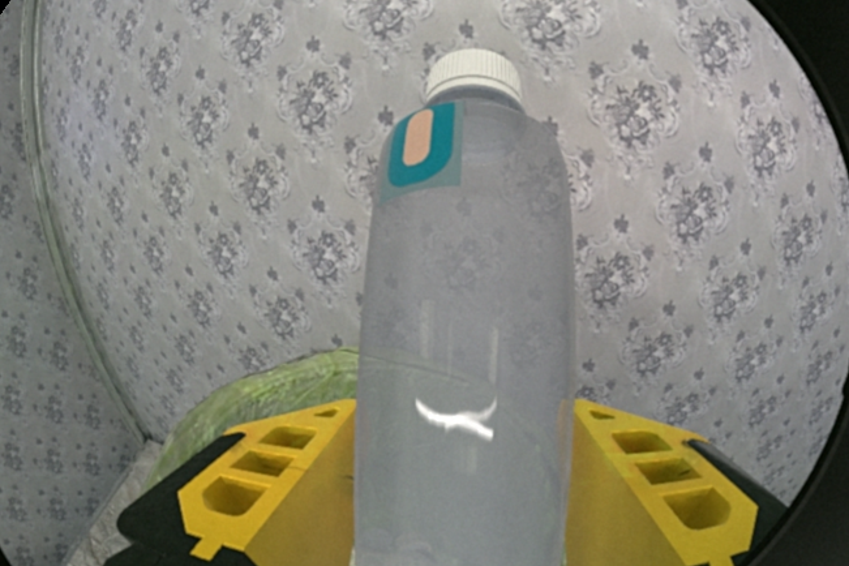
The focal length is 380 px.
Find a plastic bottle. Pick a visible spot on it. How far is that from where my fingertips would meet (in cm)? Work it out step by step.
Where the fingertips would meet: at (463, 418), depth ≈ 9.9 cm
Plastic bottle: at (494, 462), depth ≈ 6.4 cm
Forward = object depth − fingertip depth = 6.4 − 9.9 = -3.5 cm
Right of the fingertips ≈ 0.5 cm
Down from the fingertips ≈ -0.1 cm
Straight-line distance = √(forward² + right² + down²) = √((-3.5)² + 0.5² + (-0.1)²) = 3.5 cm
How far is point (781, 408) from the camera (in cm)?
30.9
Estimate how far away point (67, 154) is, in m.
0.269
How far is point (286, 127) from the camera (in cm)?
24.4
